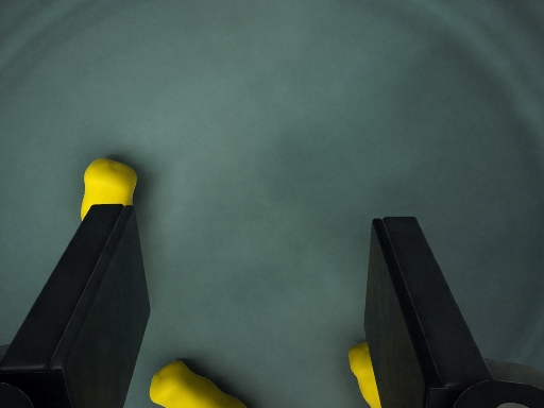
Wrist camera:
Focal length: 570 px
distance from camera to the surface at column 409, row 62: 14 cm.
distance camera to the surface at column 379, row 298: 8 cm.
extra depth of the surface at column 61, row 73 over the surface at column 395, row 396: 7 cm.
